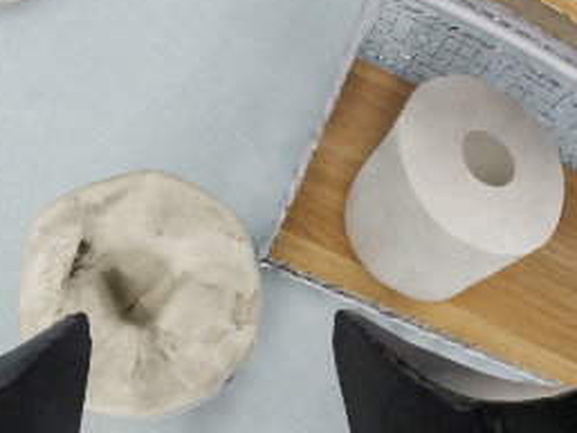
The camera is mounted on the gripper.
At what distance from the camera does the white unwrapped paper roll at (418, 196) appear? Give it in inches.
It's 9.8 in away.
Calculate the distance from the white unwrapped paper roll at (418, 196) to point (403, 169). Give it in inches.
About 0.6 in.
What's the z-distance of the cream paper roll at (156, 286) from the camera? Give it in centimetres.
Looks like 23.1 cm.
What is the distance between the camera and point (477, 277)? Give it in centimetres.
28.6 cm.
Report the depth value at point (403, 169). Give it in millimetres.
255 mm from the camera.
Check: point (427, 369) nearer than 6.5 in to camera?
yes
